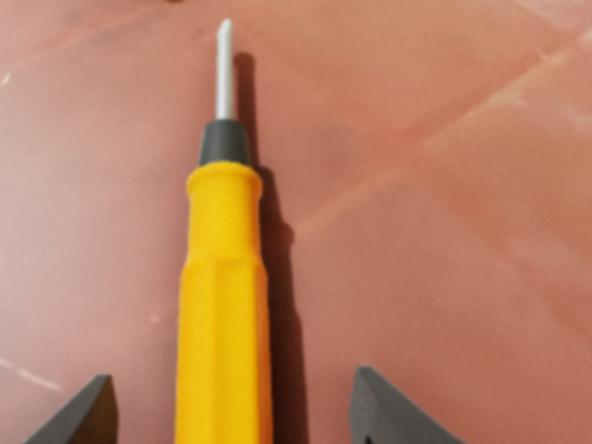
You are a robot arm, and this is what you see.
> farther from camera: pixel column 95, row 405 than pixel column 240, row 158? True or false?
False
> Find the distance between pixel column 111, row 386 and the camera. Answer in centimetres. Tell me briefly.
That's 10.6 centimetres.
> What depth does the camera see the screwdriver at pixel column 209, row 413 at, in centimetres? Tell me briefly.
Somewhere near 10.7 centimetres.
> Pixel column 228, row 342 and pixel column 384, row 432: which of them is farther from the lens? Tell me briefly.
Pixel column 228, row 342 is farther.
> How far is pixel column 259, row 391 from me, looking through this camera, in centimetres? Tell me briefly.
Roughly 11.4 centimetres from the viewpoint.
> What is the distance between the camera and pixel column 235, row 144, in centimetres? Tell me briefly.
15.0 centimetres or so.
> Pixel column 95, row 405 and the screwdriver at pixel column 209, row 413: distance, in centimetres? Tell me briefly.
Roughly 2.5 centimetres.
